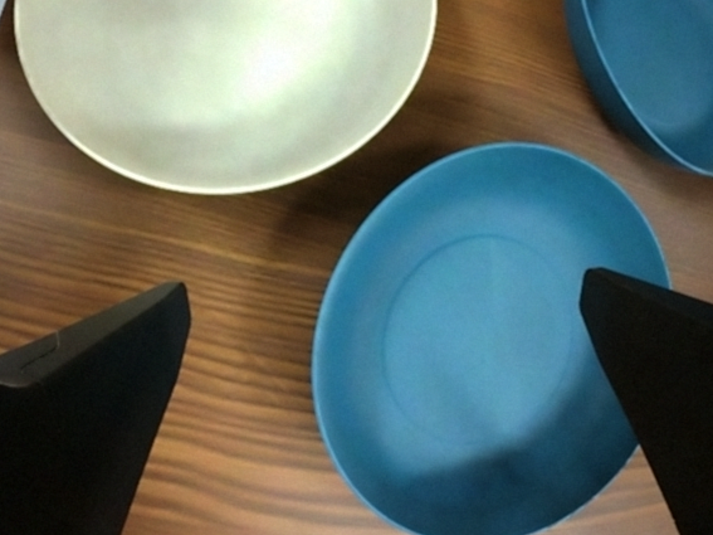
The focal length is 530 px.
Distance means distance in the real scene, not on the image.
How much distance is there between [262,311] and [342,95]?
0.12 meters

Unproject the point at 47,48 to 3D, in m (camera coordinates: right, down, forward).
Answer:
(-0.150, -0.100, 0.206)

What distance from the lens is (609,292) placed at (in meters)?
0.10

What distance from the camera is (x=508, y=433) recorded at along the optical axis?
0.940 ft

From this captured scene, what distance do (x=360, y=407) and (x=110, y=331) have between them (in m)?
0.20

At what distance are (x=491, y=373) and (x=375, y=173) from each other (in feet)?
0.42

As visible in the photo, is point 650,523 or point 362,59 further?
point 650,523

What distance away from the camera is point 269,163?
0.24m

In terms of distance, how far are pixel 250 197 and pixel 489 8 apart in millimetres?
182

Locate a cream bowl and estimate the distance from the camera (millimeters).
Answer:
[257,38], 249 millimeters

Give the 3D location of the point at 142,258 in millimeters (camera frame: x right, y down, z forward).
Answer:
(-106, -2, 246)

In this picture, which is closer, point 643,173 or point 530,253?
point 530,253

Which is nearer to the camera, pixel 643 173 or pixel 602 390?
pixel 602 390

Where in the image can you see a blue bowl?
(489, 354)

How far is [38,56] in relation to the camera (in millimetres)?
197

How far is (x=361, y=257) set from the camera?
0.834 feet

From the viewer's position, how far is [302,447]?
266mm

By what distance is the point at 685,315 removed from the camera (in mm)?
75

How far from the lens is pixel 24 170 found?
9.07 inches
